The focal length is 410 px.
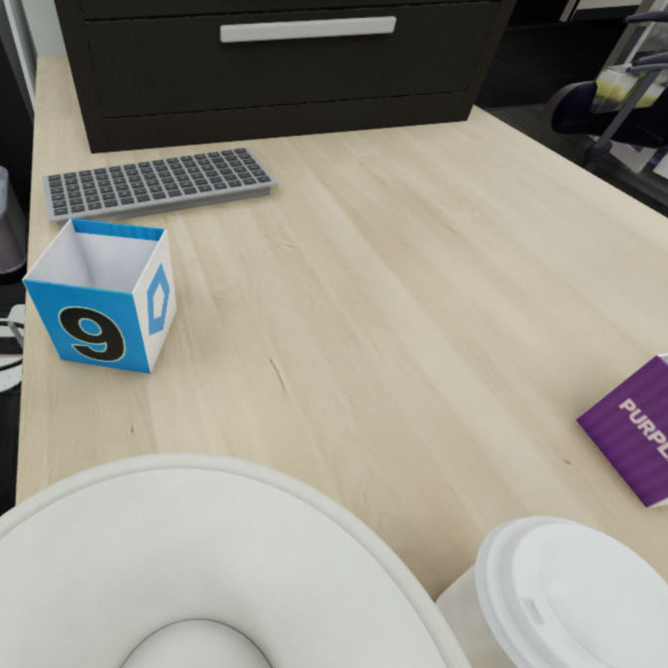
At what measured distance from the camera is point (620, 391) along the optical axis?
0.377m

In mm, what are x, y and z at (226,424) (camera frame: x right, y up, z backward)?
(-97, -82, -321)

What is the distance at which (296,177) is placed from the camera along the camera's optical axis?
0.653 m

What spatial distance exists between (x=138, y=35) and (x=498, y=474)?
679mm

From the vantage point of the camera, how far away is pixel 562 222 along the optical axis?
0.663 metres

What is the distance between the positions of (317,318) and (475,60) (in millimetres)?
594

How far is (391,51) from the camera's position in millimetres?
748

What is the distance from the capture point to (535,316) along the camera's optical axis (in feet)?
1.660

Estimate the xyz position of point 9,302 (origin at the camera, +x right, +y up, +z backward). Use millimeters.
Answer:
(-1400, 123, -1459)

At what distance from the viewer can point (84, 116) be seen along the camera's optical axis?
58.7cm

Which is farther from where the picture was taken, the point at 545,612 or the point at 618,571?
the point at 618,571

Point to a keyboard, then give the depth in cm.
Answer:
(232, 173), 59.1 cm

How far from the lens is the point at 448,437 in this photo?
1.197ft

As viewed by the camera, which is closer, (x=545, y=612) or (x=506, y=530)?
(x=545, y=612)

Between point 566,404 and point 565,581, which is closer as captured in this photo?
point 565,581

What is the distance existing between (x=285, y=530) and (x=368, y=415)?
0.286 metres

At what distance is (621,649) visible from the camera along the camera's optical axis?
0.180 metres

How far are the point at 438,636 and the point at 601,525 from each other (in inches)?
13.24
